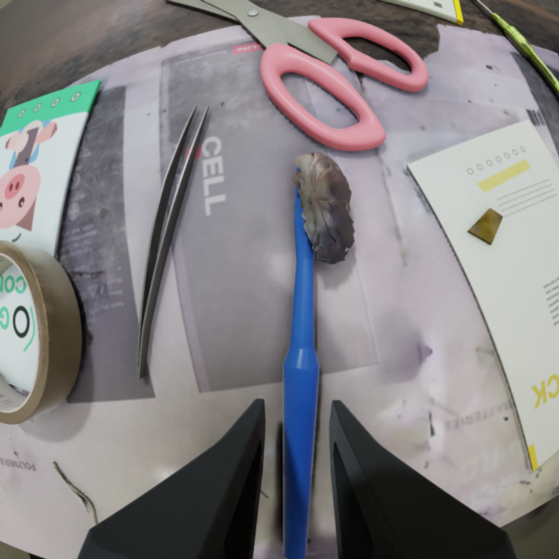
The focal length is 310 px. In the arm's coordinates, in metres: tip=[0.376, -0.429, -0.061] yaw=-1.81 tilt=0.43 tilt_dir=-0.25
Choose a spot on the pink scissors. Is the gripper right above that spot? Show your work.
Pink scissors: at (276, 64)
Going straight down, the gripper lands at: (297, 401)
Offset right in the image ≈ -0.015 m
Offset up in the image ≈ 0.159 m
Image right, in the arm's axes = (cos(yaw), sin(yaw)) = (cos(-1.81), sin(-1.81)) = (-0.237, -0.972)
Image up, in the arm's axes = (-sin(yaw), cos(yaw)) = (0.972, -0.237)
Move = offset right × image right + offset up × image up = -0.015 × (-0.237, -0.972) + 0.159 × (0.972, -0.237) = (0.158, -0.023) m
Target = tip + move = (0.376, -0.429) + (0.158, -0.023) = (0.534, -0.452) m
Length of the move = √(0.158² + (-0.023)²) = 0.160 m
Lined up (within 0.02 m)? 0.160 ≥ 0.02, so no
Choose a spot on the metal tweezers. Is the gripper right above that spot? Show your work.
Metal tweezers: at (149, 302)
Going straight down, the gripper lands at: (297, 401)
Offset right in the image ≈ -0.065 m
Offset up in the image ≈ 0.037 m
Image right, in the arm's axes = (cos(yaw), sin(yaw)) = (cos(-1.81), sin(-1.81)) = (-0.237, -0.972)
Image up, in the arm's axes = (-sin(yaw), cos(yaw)) = (0.972, -0.237)
Move = offset right × image right + offset up × image up = -0.065 × (-0.237, -0.972) + 0.037 × (0.972, -0.237) = (0.051, 0.054) m
Target = tip + move = (0.376, -0.429) + (0.051, 0.054) = (0.427, -0.375) m
Length of the move = √(0.051² + 0.054²) = 0.074 m
Lined up (within 0.02 m)? 0.074 ≥ 0.02, so no
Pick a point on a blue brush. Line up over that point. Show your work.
Blue brush: at (334, 231)
Going straight down, the gripper lands at: (297, 401)
Offset right in the image ≈ 0.013 m
Offset up in the image ≈ 0.066 m
Image right, in the arm's axes = (cos(yaw), sin(yaw)) = (cos(-1.81), sin(-1.81)) = (-0.237, -0.972)
Image up, in the arm's axes = (-sin(yaw), cos(yaw)) = (0.972, -0.237)
Move = offset right × image right + offset up × image up = 0.013 × (-0.237, -0.972) + 0.066 × (0.972, -0.237) = (0.061, -0.028) m
Target = tip + move = (0.376, -0.429) + (0.061, -0.028) = (0.437, -0.457) m
Length of the move = √(0.061² + (-0.028)²) = 0.067 m
Lined up already (within 0.02 m)? 0.067 ≥ 0.02, so no
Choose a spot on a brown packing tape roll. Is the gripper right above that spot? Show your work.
Brown packing tape roll: at (59, 330)
Going straight down, the gripper lands at: (297, 401)
Offset right in the image ≈ -0.105 m
Offset up in the image ≈ 0.023 m
Image right, in the arm's axes = (cos(yaw), sin(yaw)) = (cos(-1.81), sin(-1.81)) = (-0.237, -0.972)
Image up, in the arm's axes = (-sin(yaw), cos(yaw)) = (0.972, -0.237)
Move = offset right × image right + offset up × image up = -0.105 × (-0.237, -0.972) + 0.023 × (0.972, -0.237) = (0.047, 0.097) m
Target = tip + move = (0.376, -0.429) + (0.047, 0.097) = (0.423, -0.332) m
Length of the move = √(0.047² + 0.097²) = 0.108 m
Lined up (within 0.02 m)? 0.108 ≥ 0.02, so no
